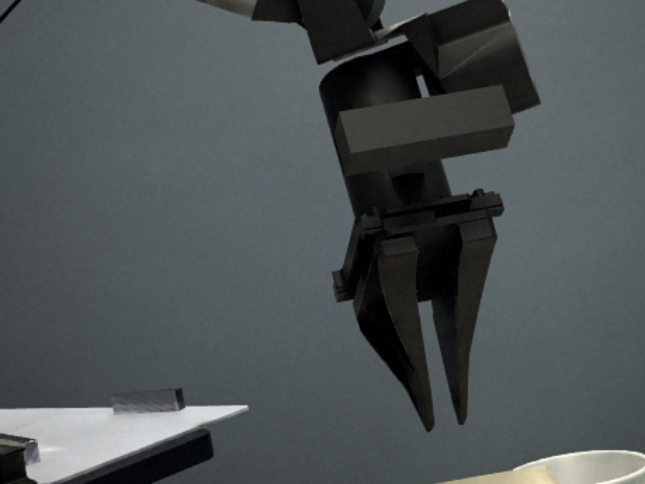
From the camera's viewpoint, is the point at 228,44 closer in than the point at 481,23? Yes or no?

no

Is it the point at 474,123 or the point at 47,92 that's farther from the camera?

The farther one is the point at 47,92.

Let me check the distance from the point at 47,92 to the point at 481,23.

Best guess: 1.09 metres.

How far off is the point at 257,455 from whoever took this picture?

Somewhere near 2.15 metres.

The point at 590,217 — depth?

The point at 590,217 sits about 2.23 metres away.

